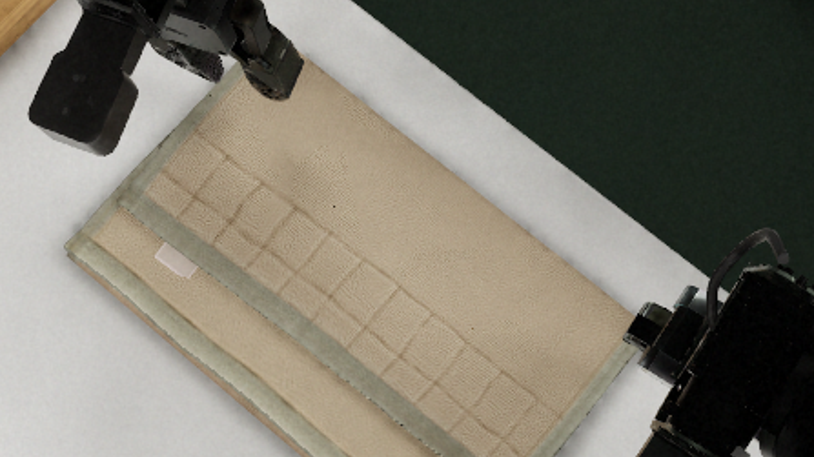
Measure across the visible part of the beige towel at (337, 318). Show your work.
Real span ≈ 21.1 cm
Opposite edges: (255, 416), (457, 176)
Span in the image = √((457 − 255)² + (416 − 176)²) = 314 px
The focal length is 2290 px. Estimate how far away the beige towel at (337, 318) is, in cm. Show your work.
Distance = focal length × real span ÷ span in the image = 2290 × 21.1 ÷ 314 = 153.9 cm
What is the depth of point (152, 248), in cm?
152.6
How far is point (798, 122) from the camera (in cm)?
201.7
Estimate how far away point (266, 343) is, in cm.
149.9
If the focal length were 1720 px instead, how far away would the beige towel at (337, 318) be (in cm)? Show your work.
Distance = focal length × real span ÷ span in the image = 1720 × 21.1 ÷ 314 = 115.6 cm
